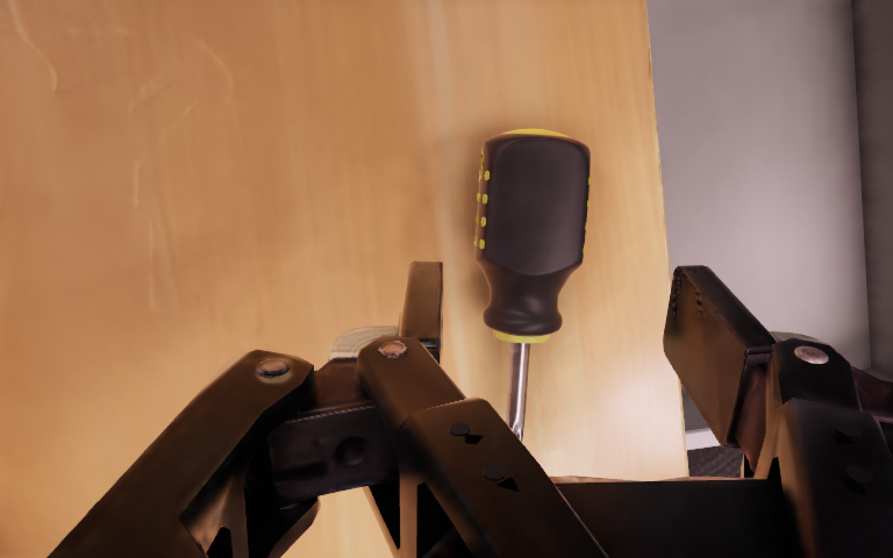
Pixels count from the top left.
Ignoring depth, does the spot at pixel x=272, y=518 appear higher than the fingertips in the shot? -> no
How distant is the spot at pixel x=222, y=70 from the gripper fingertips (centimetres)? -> 13.0 centimeters
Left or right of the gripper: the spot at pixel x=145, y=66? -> left
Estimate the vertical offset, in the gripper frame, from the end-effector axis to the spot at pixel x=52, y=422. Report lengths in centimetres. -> 6.8 centimeters down
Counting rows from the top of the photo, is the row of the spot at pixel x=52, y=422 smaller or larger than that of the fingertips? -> larger
